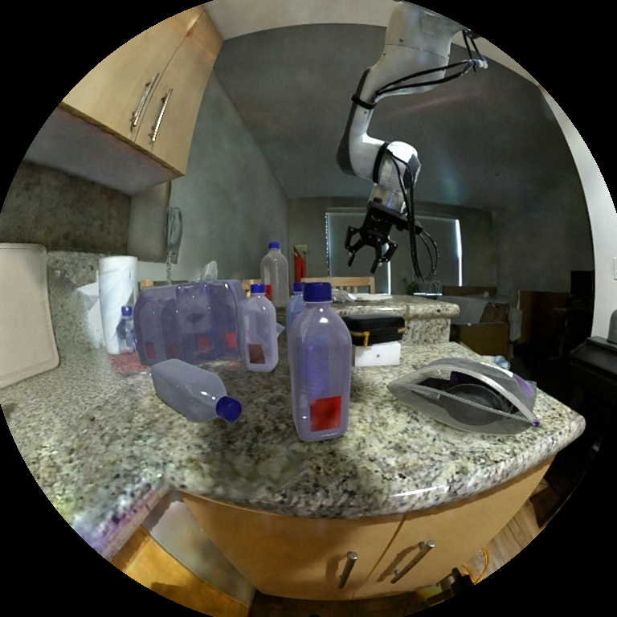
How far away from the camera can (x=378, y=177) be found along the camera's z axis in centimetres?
38.2

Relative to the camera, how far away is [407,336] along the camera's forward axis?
1.917 ft

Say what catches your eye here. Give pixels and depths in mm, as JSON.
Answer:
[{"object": "black case", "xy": [365, 329], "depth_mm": 437}, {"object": "plastic package", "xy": [427, 384], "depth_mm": 327}, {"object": "clear bottle", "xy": [253, 328], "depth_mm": 428}, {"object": "cabinet door", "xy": [163, 119], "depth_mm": 409}]

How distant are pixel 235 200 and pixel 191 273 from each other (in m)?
0.95

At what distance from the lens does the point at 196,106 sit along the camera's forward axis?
542 millimetres

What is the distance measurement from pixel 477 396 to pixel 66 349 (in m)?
0.97

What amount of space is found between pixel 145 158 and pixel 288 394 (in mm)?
750

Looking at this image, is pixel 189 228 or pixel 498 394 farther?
pixel 189 228

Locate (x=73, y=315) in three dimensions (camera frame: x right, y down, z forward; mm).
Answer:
(-748, 22, 422)

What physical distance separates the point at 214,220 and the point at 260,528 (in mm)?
1668

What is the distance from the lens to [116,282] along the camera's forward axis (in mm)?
475

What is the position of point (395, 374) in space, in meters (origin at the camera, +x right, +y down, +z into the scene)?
(0.171, 0.130, 0.400)

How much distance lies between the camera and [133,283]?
536mm

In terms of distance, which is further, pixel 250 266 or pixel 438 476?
pixel 250 266

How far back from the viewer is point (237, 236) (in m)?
1.85

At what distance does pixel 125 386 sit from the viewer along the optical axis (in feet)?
1.04

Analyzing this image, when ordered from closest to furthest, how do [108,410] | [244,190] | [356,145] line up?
[108,410], [356,145], [244,190]

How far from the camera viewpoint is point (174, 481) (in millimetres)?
151
